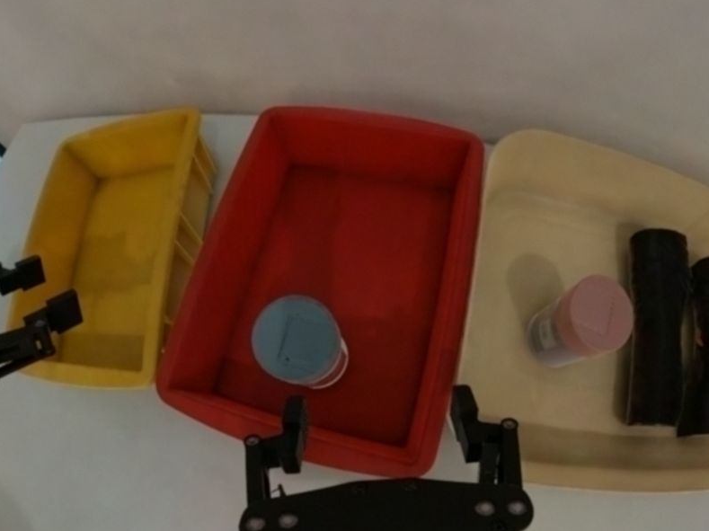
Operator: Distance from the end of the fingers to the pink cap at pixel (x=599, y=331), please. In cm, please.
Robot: 14.5 centimetres.
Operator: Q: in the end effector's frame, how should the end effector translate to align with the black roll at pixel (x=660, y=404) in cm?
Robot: 21.8 centimetres right / 5.0 centimetres down.
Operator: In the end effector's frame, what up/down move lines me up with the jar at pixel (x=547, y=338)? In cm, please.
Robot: 1.2 centimetres down.
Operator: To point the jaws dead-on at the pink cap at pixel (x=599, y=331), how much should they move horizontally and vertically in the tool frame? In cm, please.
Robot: 13.8 centimetres right / 1.2 centimetres up.
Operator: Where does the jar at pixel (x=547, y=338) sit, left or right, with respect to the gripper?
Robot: Right.
